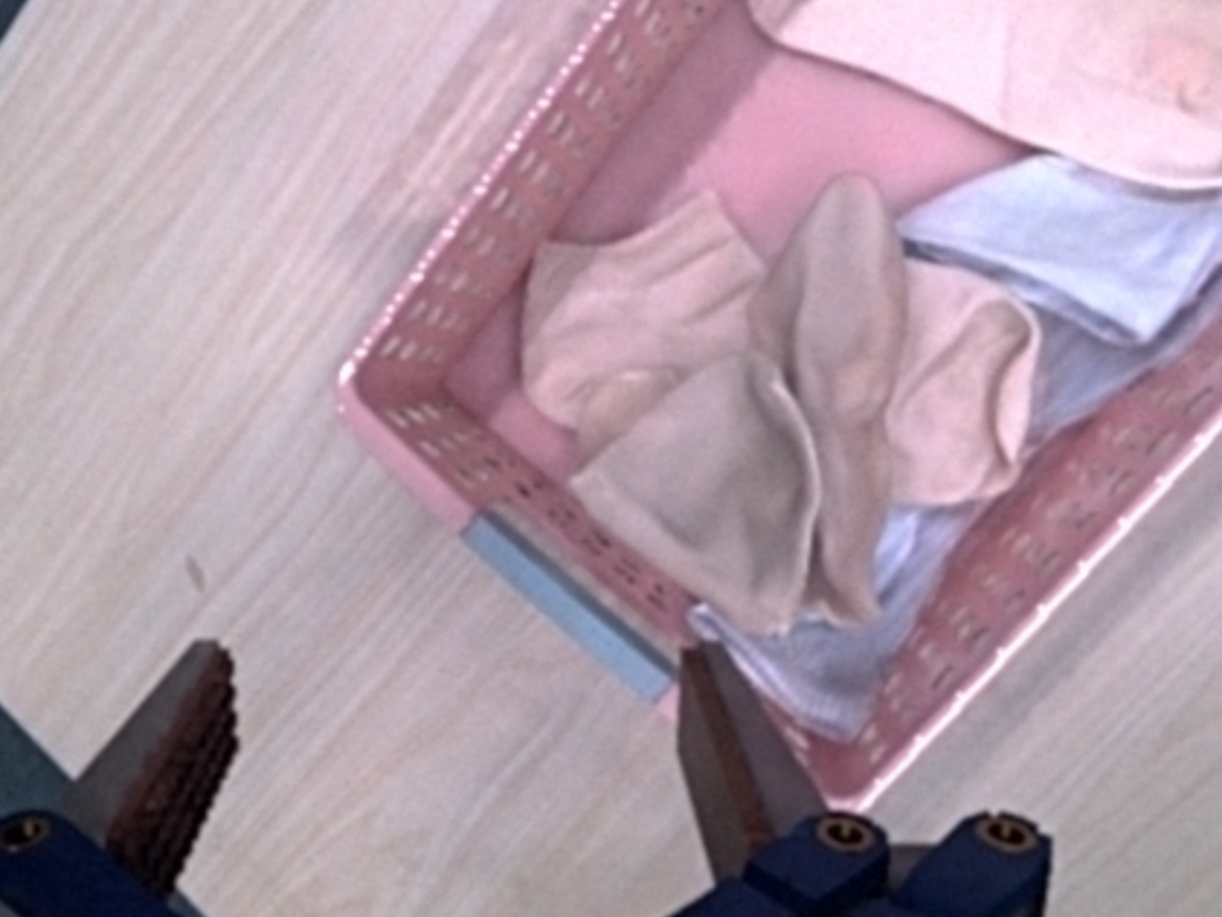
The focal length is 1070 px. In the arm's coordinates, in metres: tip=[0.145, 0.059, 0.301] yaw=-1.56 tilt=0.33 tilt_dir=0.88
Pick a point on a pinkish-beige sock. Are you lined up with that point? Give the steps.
Pinkish-beige sock: at (642, 436)
Going straight down, the gripper lands at: (629, 527)
Error right in the picture ≈ 0.012 m
Error up in the picture ≈ 0.037 m
Picture right, in the arm's axes = (cos(yaw), sin(yaw)) = (cos(-1.56), sin(-1.56)) = (0.011, -1.000)
Picture up, in the arm's axes = (-sin(yaw), cos(yaw)) = (1.000, 0.011)
Move = error right × picture right + error up × picture up = 0.012 × (0.011, -1.000) + 0.037 × (1.000, 0.011) = (0.037, -0.012) m
Target = tip + move = (0.145, 0.059) + (0.037, -0.012) = (0.182, 0.047) m
Distance to move = √(0.037² + (-0.012)²) = 0.039 m
Lined up (within 0.02 m)? 0.039 ≥ 0.02, so no
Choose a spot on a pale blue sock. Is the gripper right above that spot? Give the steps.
Pale blue sock: at (1052, 227)
Going straight down, the gripper lands at: (629, 527)
Error right in the picture ≈ 0.140 m
Error up in the picture ≈ 0.104 m
Picture right, in the arm's axes = (cos(yaw), sin(yaw)) = (cos(-1.56), sin(-1.56)) = (0.011, -1.000)
Picture up, in the arm's axes = (-sin(yaw), cos(yaw)) = (1.000, 0.011)
Move = error right × picture right + error up × picture up = 0.140 × (0.011, -1.000) + 0.104 × (1.000, 0.011) = (0.106, -0.139) m
Target = tip + move = (0.145, 0.059) + (0.106, -0.139) = (0.251, -0.080) m
Distance to move = √(0.106² + (-0.139)²) = 0.175 m
Lined up (within 0.02 m)? 0.175 ≥ 0.02, so no
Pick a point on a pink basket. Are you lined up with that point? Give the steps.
Pink basket: at (759, 108)
Going straight down, the gripper lands at: (629, 527)
Error right in the picture ≈ 0.047 m
Error up in the picture ≈ 0.155 m
Picture right, in the arm's axes = (cos(yaw), sin(yaw)) = (cos(-1.56), sin(-1.56)) = (0.011, -1.000)
Picture up, in the arm's axes = (-sin(yaw), cos(yaw)) = (1.000, 0.011)
Move = error right × picture right + error up × picture up = 0.047 × (0.011, -1.000) + 0.155 × (1.000, 0.011) = (0.156, -0.045) m
Target = tip + move = (0.145, 0.059) + (0.156, -0.045) = (0.301, 0.014) m
Distance to move = √(0.156² + (-0.045)²) = 0.162 m
Lined up (within 0.02 m)? 0.162 ≥ 0.02, so no
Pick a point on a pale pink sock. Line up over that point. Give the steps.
Pale pink sock: at (933, 1)
Going straight down, the gripper lands at: (629, 527)
Error right in the picture ≈ 0.105 m
Error up in the picture ≈ 0.185 m
Picture right, in the arm's axes = (cos(yaw), sin(yaw)) = (cos(-1.56), sin(-1.56)) = (0.011, -1.000)
Picture up, in the arm's axes = (-sin(yaw), cos(yaw)) = (1.000, 0.011)
Move = error right × picture right + error up × picture up = 0.105 × (0.011, -1.000) + 0.185 × (1.000, 0.011) = (0.186, -0.103) m
Target = tip + move = (0.145, 0.059) + (0.186, -0.103) = (0.331, -0.044) m
Distance to move = √(0.186² + (-0.103)²) = 0.213 m
Already lined up (within 0.02 m)? 0.213 ≥ 0.02, so no
